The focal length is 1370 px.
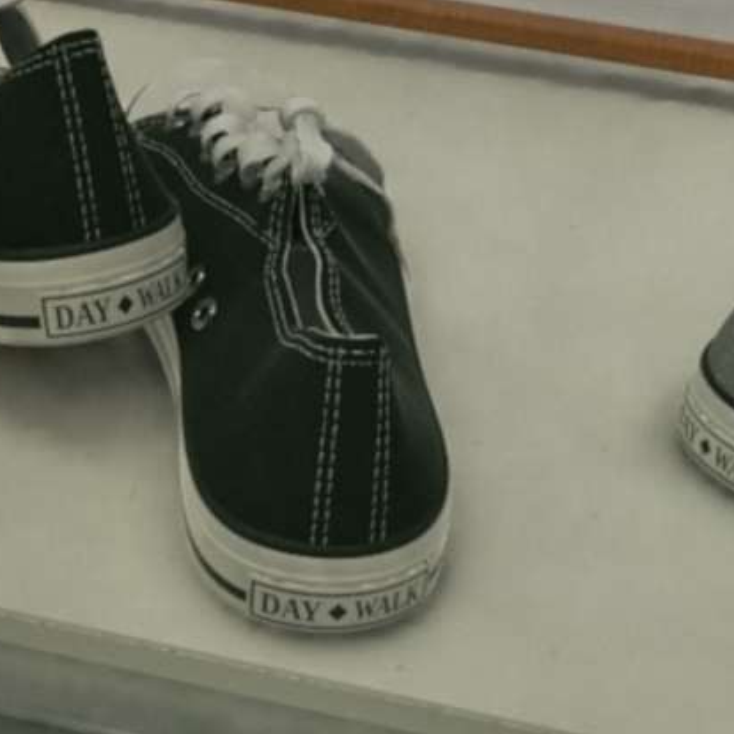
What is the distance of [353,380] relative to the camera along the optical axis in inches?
11.11

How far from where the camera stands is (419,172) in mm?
521

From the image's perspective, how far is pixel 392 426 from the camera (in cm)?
29.3

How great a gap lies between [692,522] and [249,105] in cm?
18.0

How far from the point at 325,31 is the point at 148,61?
9.1 cm

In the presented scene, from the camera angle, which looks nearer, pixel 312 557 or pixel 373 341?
pixel 373 341

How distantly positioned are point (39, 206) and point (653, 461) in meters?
0.18

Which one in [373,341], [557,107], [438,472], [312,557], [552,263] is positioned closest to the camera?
[373,341]

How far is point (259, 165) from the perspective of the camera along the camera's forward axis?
37.1cm

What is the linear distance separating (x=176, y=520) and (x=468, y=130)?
266mm

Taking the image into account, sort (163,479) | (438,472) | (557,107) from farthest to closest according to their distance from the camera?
(557,107) → (163,479) → (438,472)

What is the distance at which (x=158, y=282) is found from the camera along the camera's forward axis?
1.138ft

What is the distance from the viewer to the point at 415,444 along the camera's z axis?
12.12 inches

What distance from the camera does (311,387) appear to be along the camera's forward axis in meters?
0.29

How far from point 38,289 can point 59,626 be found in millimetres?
82

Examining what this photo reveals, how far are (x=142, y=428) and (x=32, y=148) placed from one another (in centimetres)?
8.8

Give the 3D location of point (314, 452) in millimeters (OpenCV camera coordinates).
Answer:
(-11, 18, 291)

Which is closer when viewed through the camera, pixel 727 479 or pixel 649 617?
pixel 649 617

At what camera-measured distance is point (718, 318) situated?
17.81 inches

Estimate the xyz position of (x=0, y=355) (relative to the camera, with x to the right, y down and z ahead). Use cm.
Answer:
(-10.7, -0.3, 39.7)

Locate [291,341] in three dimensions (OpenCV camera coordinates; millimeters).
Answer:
(-17, -6, 306)

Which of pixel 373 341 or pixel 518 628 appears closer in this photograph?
pixel 373 341

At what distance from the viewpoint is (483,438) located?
1.265ft
